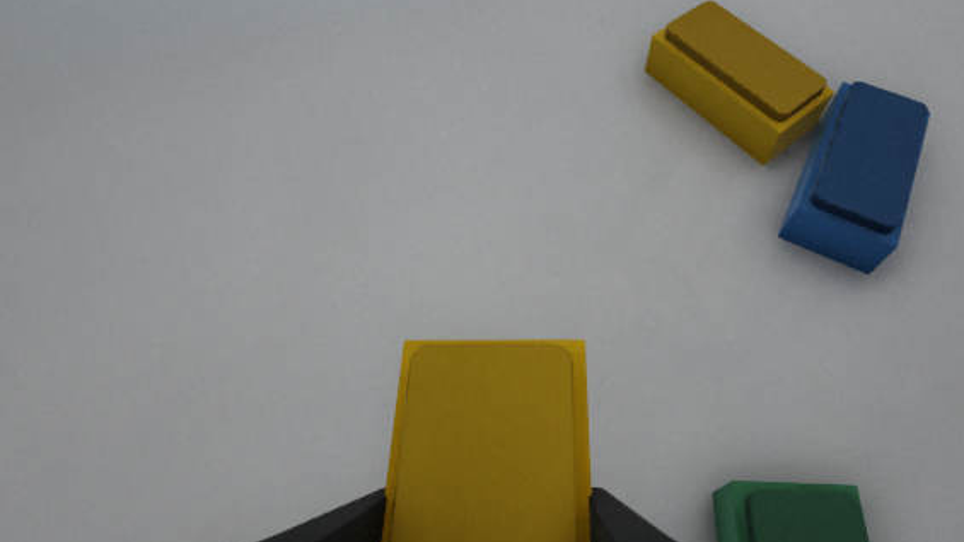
Prompt: How much reach is still needed along the approach axis to get level with the blue brick located at (871, 150)?
Response: 11.0 centimetres

Prompt: alignment move for the blue brick located at (871, 150)?
Response: Right by 11.7 centimetres, up by 6.0 centimetres

Prompt: Before approaching the yellow brick located at (766, 84), how far must I move horizontally and vertically to be lined up?
Response: Right by 8.8 centimetres, up by 8.4 centimetres

Prompt: I'd like the distance from the camera to the yellow brick located at (766, 84).
Response: 21.8 centimetres

